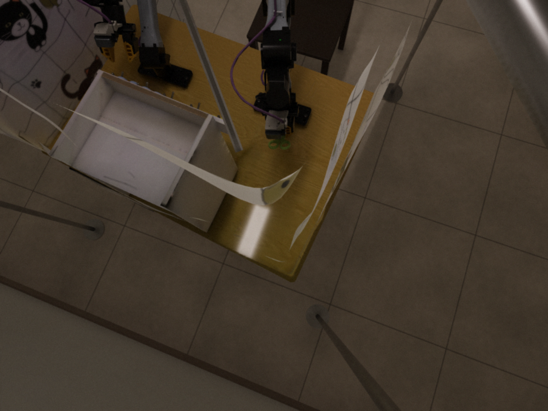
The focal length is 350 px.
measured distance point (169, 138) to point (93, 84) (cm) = 21.9
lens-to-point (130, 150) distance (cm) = 90.1
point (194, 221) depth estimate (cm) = 101.4
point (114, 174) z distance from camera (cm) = 88.9
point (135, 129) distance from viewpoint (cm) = 91.3
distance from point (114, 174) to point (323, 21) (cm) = 127.5
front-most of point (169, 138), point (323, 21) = point (169, 138)
